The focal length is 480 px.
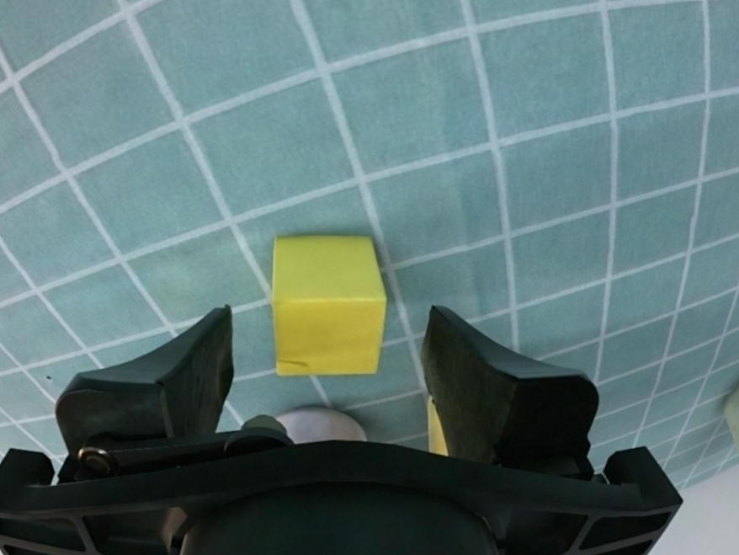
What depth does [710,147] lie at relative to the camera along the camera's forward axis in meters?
0.162

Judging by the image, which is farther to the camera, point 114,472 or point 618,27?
point 618,27

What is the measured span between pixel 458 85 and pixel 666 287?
15.0 cm

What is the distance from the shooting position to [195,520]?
0.065 m

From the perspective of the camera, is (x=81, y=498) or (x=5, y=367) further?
(x=5, y=367)

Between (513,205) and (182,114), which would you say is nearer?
(182,114)

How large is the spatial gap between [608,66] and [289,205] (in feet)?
0.394

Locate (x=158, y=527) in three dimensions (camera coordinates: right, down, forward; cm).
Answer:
(-3.7, 4.5, 7.2)

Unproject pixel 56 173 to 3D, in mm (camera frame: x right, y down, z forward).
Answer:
(-107, -37, 139)

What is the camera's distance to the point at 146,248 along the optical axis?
16.3cm

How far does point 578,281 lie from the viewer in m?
0.198

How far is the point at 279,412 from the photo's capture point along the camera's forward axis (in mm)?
230

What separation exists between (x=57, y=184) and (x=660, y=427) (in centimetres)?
38.4

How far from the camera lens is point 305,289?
0.145 m

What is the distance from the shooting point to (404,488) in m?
0.064

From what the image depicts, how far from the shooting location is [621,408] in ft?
0.887

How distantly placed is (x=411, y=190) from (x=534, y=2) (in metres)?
0.075
